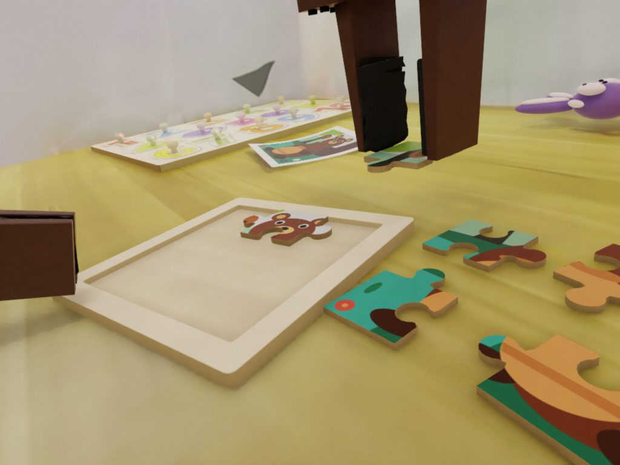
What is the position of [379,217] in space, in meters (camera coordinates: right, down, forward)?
(0.031, -0.007, 0.196)

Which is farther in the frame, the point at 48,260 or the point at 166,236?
the point at 166,236

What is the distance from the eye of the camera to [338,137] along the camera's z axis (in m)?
0.379

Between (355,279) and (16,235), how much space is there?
112 mm

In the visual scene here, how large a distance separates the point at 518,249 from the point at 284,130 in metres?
0.315

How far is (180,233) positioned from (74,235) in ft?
0.190

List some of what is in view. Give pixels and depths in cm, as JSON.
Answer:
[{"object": "rabbit toy", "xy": [600, 97], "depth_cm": 28.3}, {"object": "pale wooden puzzle board", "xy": [225, 278], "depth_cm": 16.9}]

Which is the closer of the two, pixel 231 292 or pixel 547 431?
pixel 547 431

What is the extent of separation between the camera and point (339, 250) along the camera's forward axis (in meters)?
0.176

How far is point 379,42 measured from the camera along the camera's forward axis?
7.45 inches

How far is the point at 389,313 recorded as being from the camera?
0.434ft

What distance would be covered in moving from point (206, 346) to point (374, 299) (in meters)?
0.053

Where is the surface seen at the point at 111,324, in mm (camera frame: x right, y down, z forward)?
(-67, 31, 151)

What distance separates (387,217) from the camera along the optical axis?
19.4 cm

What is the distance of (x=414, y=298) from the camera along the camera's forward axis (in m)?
0.138

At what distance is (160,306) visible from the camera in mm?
157

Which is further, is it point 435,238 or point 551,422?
point 435,238

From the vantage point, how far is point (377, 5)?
184 mm
